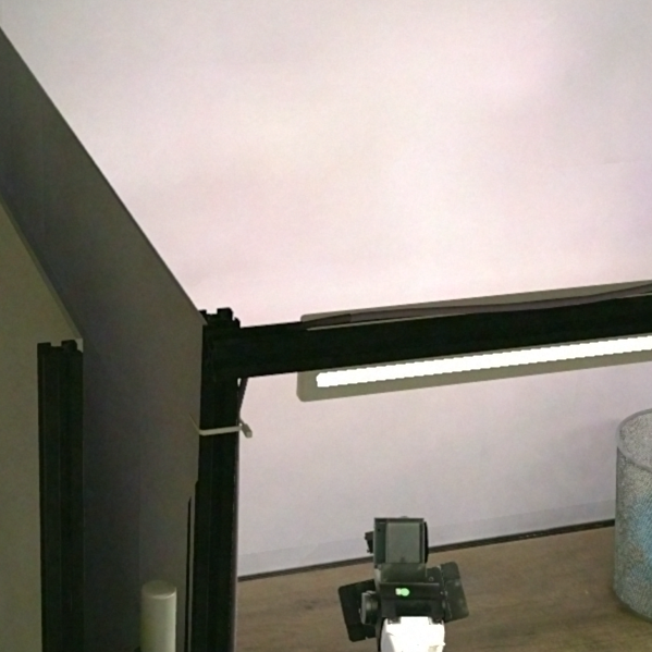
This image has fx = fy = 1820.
Report the depth value at the spot at pixel (271, 346).
a) 1.36 meters
b) 0.93 meters
Answer:
a
Which has the lower depth value, the spot at pixel (447, 571) or the spot at pixel (10, 574)?
a) the spot at pixel (10, 574)
b) the spot at pixel (447, 571)
Answer:
a
I'm checking: the spot at pixel (377, 355) further than 0.72 meters from the camera?
a) No
b) Yes
Answer:
b
Compute the norm of the vector from the spot at pixel (271, 346) to the spot at pixel (10, 574).
a) 0.16 meters
b) 0.25 meters
c) 0.39 meters
d) 0.59 meters
Answer:
d
What's the depth of the spot at pixel (361, 585) in this frame?
a) 2.12 meters
b) 1.49 meters
Answer:
a
The spot at pixel (369, 533) and the spot at pixel (32, 430): which one is nearer to the camera?
a) the spot at pixel (32, 430)
b) the spot at pixel (369, 533)
Answer:
a
From the spot at pixel (32, 430), how far is the spot at pixel (447, 571)?
a) 0.68 meters
b) 1.09 meters
c) 1.75 meters
Answer:
a
